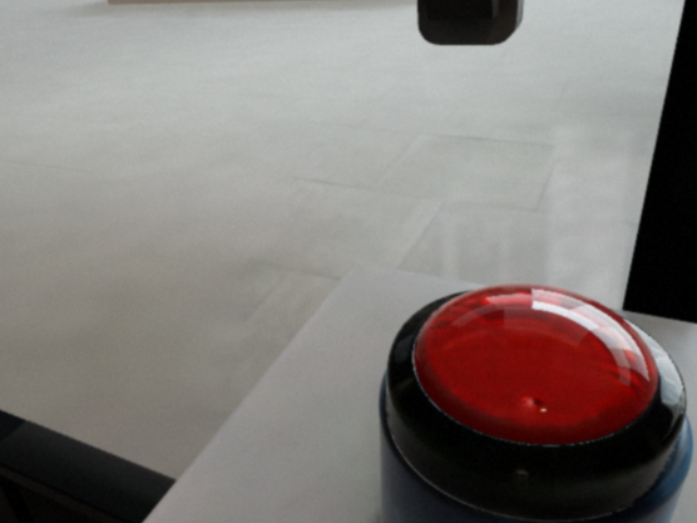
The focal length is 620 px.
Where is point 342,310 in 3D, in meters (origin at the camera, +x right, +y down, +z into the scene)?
(-0.004, 0.034, 0.436)

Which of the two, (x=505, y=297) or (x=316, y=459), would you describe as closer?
(x=505, y=297)

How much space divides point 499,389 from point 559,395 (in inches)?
0.68

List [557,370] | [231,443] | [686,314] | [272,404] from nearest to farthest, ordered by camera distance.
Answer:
1. [557,370]
2. [231,443]
3. [272,404]
4. [686,314]

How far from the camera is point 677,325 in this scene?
15.99 inches

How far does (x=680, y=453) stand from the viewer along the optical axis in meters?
0.210

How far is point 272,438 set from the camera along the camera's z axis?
33.6 cm

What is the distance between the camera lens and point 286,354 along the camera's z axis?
15.64 inches

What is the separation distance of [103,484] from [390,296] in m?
0.722

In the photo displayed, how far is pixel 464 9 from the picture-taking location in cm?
13.4

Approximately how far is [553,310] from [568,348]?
1.7cm

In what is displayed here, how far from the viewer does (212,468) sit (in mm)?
320

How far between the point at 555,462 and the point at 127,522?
2.824 feet

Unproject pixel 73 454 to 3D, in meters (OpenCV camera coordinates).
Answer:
(-0.457, 0.321, 0.999)

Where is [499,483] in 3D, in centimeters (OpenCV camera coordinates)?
(4.4, 6.6, 18.9)

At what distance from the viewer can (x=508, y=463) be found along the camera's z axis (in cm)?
18.8

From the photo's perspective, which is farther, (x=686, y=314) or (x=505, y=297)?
(x=686, y=314)

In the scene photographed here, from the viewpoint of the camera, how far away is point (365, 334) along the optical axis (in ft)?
1.351

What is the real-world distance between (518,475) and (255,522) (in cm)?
15.3

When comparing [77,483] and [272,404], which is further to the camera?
[77,483]

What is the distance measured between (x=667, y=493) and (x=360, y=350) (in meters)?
0.218

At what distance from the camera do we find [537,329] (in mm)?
209

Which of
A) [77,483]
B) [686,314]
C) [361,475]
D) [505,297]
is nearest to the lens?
[505,297]
